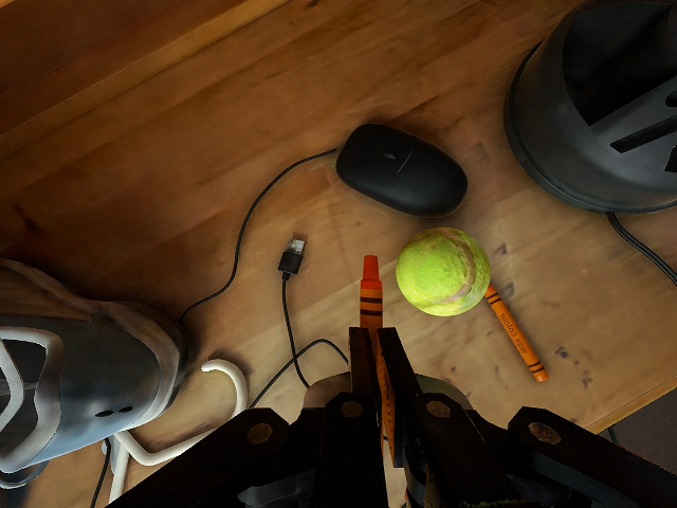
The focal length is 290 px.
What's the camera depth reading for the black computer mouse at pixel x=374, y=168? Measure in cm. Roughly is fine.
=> 23 cm
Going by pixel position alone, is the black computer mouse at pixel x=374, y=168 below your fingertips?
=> No
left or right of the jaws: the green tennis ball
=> Right
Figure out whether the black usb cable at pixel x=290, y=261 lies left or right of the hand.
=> Left
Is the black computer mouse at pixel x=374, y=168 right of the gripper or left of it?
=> Right
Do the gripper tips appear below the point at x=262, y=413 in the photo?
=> No
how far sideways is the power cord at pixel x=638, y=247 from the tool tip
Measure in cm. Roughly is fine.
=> Right by 21 cm
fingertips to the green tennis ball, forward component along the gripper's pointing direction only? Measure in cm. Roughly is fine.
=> 8 cm
